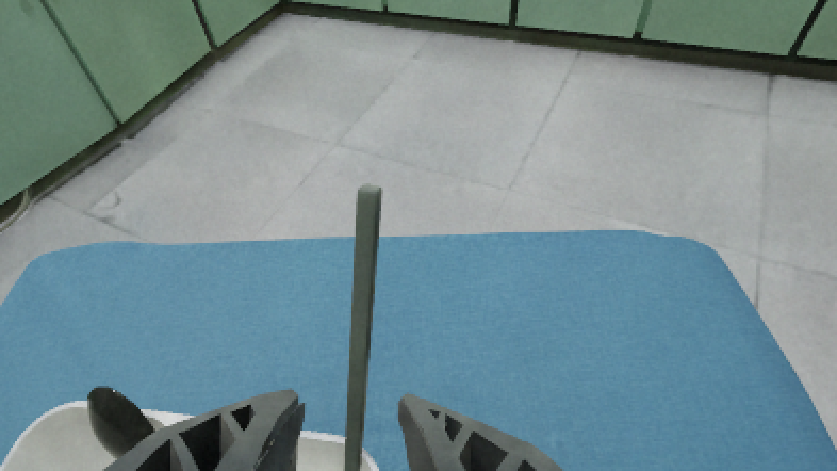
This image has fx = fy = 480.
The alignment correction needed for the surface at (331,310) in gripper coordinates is 3 cm to the left and 5 cm down.
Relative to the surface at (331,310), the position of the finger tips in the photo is lower.
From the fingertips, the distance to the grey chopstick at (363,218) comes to 5 cm.
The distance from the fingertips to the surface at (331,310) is 25 cm.
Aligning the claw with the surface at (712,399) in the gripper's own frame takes 22 cm to the right and 8 cm down.
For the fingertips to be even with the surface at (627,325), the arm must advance 21 cm.
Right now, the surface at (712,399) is 29 cm from the gripper tips.
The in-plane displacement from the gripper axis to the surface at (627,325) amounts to 19 cm to the right and 5 cm down.
